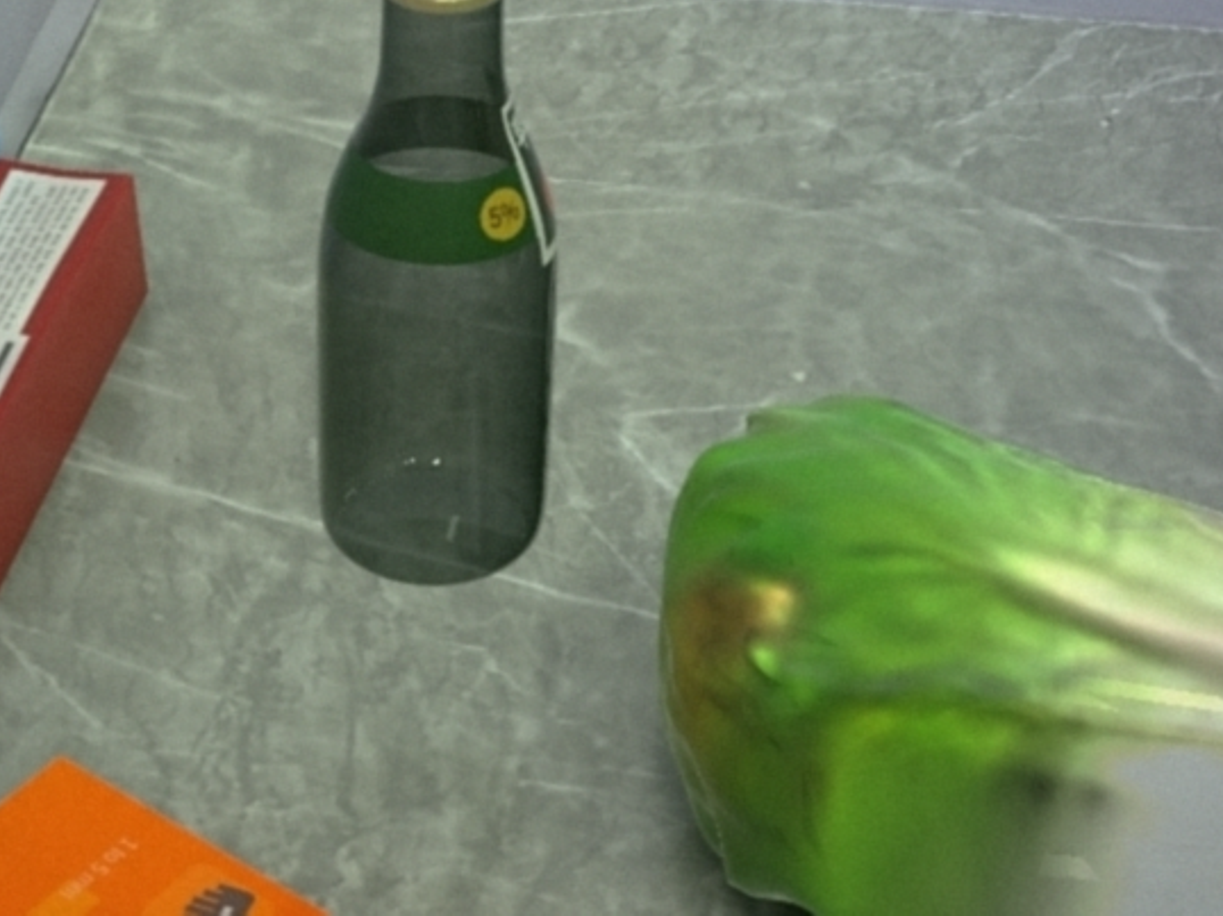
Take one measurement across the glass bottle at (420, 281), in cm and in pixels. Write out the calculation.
Actual size ~ 6.4 cm
Opposite edges: (316, 281), (556, 281)
Size in pixels = 556 - 316 = 240 px
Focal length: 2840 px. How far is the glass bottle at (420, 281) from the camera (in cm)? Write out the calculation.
Distance = focal length * actual size / size in pixels = 2840 * 6.4 / 240 = 75.7 cm
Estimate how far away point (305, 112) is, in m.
1.016
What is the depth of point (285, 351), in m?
0.886
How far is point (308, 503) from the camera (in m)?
0.819
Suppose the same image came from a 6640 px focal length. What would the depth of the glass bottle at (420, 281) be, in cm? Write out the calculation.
Distance = focal length * actual size / size in pixels = 6640 * 6.4 / 240 = 177.1 cm
